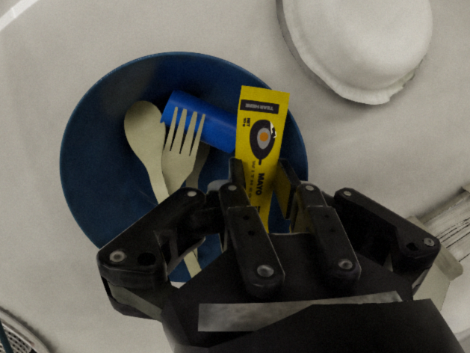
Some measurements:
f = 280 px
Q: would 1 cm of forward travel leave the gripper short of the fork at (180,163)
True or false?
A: True
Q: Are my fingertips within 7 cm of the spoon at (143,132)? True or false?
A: False
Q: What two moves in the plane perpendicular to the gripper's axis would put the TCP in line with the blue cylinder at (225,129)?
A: It's 0.7 in left and 0.7 in up in the gripper's frame.
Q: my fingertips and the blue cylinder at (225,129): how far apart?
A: Close to 1.8 in.
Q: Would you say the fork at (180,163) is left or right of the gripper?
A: I'm going with left.
